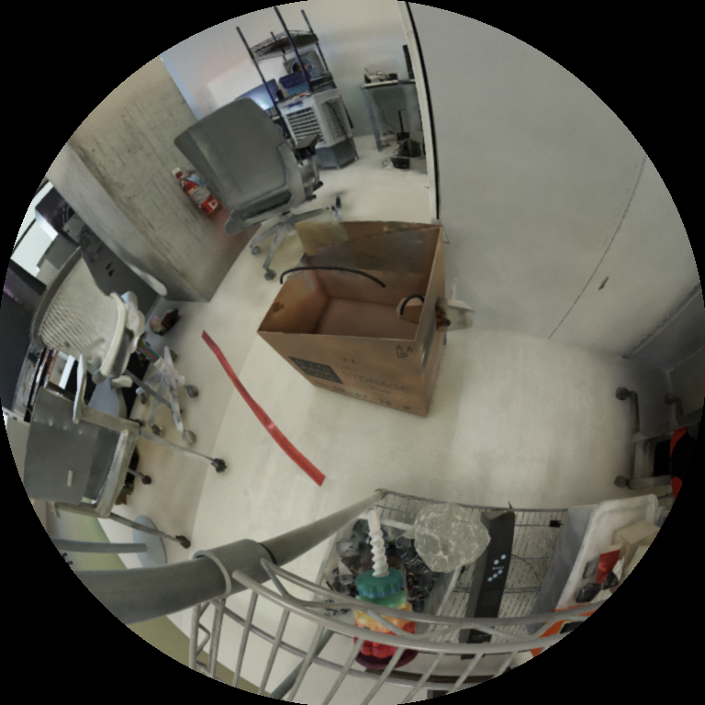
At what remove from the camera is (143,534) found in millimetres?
737

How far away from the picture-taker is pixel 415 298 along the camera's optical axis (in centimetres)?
55.6

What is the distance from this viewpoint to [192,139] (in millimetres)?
532

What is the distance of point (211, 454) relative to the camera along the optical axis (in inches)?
35.42

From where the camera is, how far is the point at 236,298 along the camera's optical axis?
4.313ft

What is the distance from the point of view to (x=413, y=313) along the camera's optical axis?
0.558 meters

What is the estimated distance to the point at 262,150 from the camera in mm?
687

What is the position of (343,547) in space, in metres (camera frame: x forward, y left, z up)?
(0.446, 0.020, -0.457)

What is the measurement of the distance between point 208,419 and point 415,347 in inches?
40.72

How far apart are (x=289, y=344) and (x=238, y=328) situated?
0.757 m

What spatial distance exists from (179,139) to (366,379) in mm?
1135

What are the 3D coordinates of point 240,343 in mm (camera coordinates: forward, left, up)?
(1137, 563, 44)

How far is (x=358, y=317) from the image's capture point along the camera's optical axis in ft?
2.724

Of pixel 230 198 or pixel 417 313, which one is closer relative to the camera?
pixel 417 313

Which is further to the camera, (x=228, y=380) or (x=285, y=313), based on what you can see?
(x=228, y=380)

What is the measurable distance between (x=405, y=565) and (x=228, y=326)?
132.0 cm

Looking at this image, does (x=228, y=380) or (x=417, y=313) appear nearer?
(x=417, y=313)
